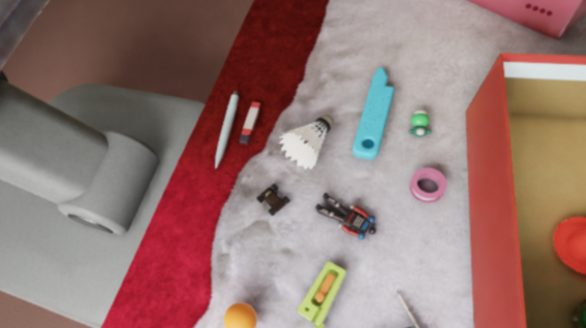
Out of the white shuttlecock and the lime green toy at column 310, row 307, which is closer in?

the lime green toy

How far off is the small rectangular bar at column 249, row 119 from the white shuttlecock at column 296, row 146, in inches?

approximately 3.5 in

Where along the depth axis is the pink spool, counting from the camera, in inches?

approximately 20.7 in

How wide is the lime green toy at column 310, row 307, so I know how far to open the claw, in inches?

approximately 1.2 in

